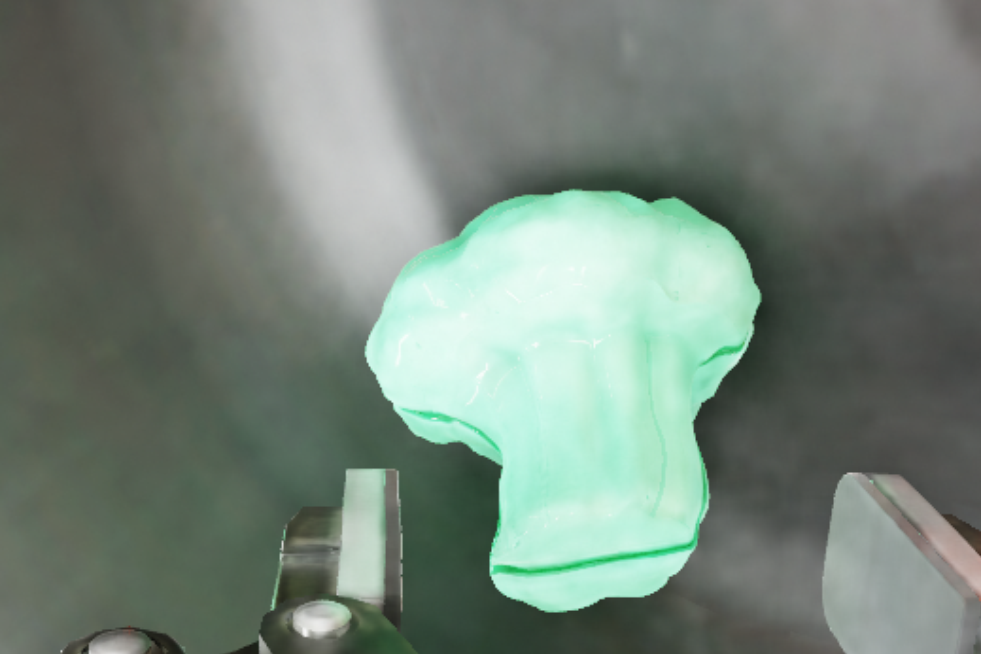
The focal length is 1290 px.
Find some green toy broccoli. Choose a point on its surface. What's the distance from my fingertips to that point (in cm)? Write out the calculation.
Where the fingertips would meet: pixel (607, 523), depth ≈ 17.2 cm
Green toy broccoli: pixel (611, 343), depth ≈ 17.6 cm
Forward = object depth − fingertip depth = 17.6 − 17.2 = 0.4 cm
Right of the fingertips ≈ 0.1 cm
Down from the fingertips ≈ -2.4 cm
Distance = √(forward² + right² + down²) = √(0.4² + 0.1² + (-2.4)²) = 2.4 cm
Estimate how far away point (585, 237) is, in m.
0.172
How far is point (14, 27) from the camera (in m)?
0.175
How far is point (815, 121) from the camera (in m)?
0.184
